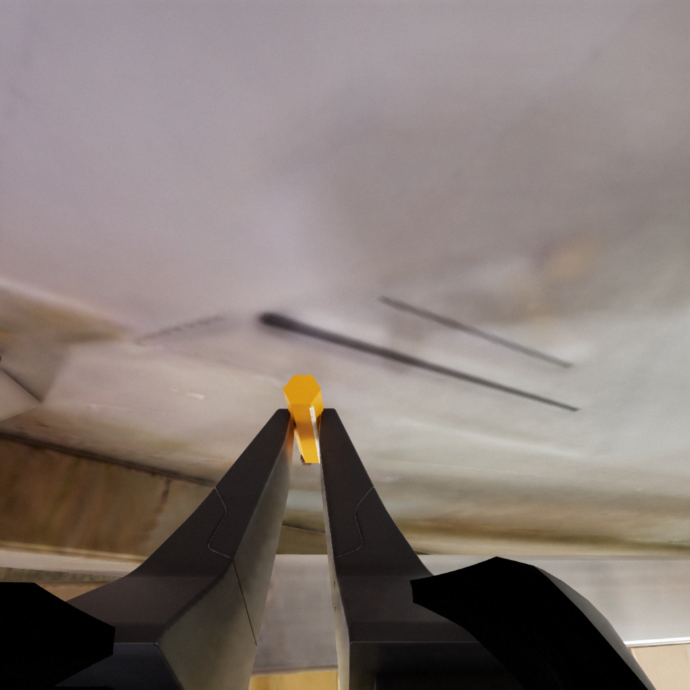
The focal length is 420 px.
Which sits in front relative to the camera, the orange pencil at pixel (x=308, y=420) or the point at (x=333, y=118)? point at (x=333, y=118)
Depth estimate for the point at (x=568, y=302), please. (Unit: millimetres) 135
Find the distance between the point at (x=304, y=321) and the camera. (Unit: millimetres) 138
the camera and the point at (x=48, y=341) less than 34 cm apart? Yep.
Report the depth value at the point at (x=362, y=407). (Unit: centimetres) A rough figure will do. 19
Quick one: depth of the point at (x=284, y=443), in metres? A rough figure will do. 0.11
